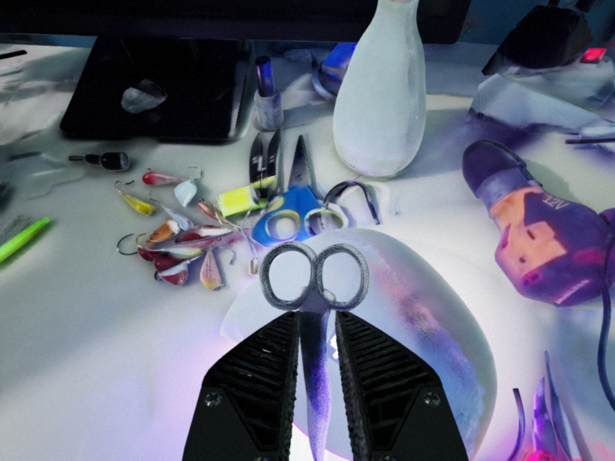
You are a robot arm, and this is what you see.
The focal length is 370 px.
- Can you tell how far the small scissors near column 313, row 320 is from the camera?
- 15.7 cm
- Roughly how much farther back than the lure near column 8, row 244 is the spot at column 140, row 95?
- 7.4 cm
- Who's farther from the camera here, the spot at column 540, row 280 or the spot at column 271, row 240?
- The spot at column 271, row 240
